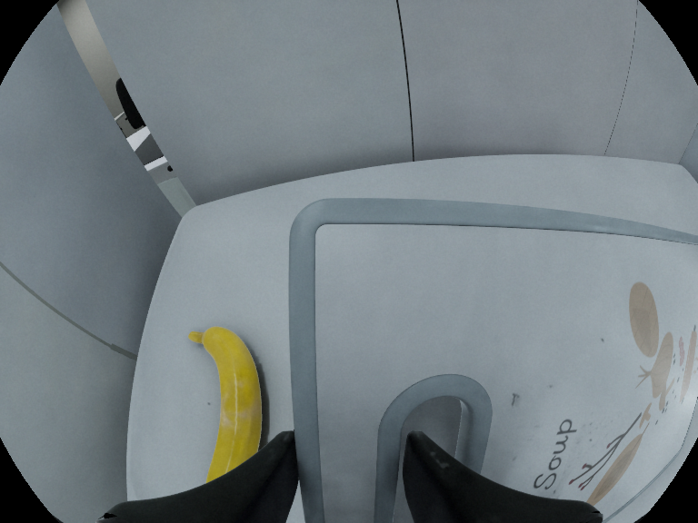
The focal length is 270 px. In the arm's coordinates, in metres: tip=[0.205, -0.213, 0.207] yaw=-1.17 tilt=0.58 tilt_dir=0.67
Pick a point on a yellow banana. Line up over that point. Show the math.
Yellow banana: pixel (244, 418)
Where the gripper would land: (377, 434)
Gap right in the image ≈ -0.100 m
Gap up in the image ≈ 0.008 m
Image right, in the arm's axes = (cos(yaw), sin(yaw)) = (cos(-1.17), sin(-1.17)) = (0.390, -0.921)
Image up, in the arm's axes = (-sin(yaw), cos(yaw)) = (0.921, 0.390)
Move = gap right × image right + gap up × image up = -0.100 × (0.390, -0.921) + 0.008 × (0.921, 0.390) = (-0.032, 0.095) m
Target = tip + move = (0.205, -0.213) + (-0.032, 0.095) = (0.173, -0.118) m
Distance to move = √((-0.032)² + 0.095²) = 0.100 m
Lined up already (within 0.02 m)? 0.100 ≥ 0.02, so no
